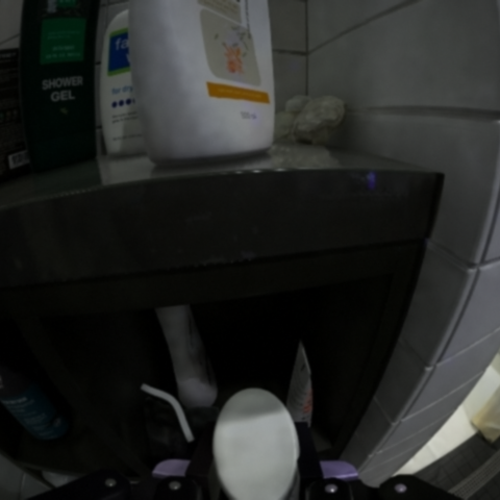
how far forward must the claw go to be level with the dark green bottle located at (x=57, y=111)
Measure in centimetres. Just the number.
5.6
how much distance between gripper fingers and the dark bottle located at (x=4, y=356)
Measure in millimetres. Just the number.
247
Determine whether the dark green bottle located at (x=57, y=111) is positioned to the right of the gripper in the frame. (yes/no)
no
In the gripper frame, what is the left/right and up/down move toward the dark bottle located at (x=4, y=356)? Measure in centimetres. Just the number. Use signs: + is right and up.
-24.0, -1.3
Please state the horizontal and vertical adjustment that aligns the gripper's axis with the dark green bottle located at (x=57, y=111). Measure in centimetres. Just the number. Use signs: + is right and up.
-18.3, 20.9
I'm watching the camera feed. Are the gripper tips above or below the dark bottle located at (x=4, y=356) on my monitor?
below
